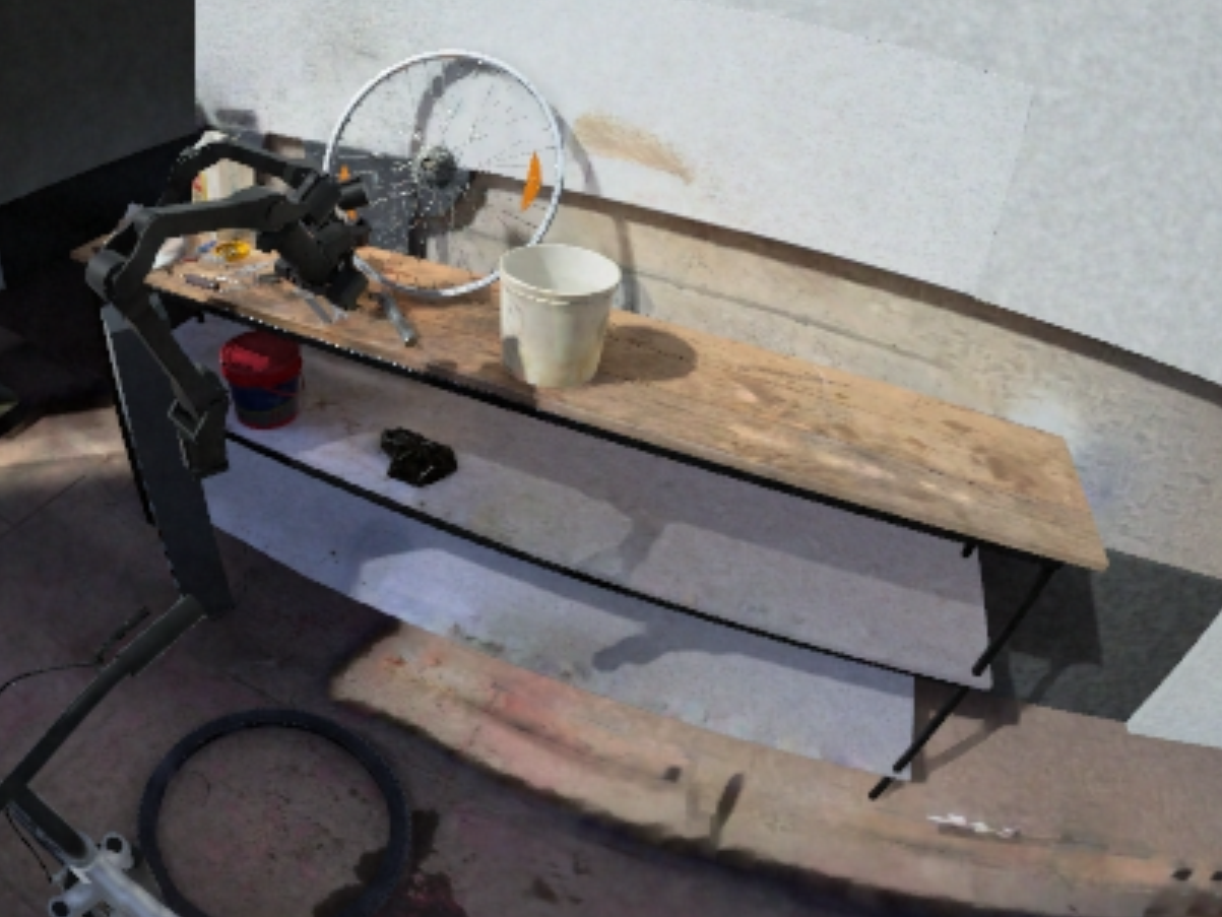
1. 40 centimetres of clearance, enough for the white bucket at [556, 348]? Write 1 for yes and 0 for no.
1
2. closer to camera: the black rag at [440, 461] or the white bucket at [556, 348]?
The white bucket.
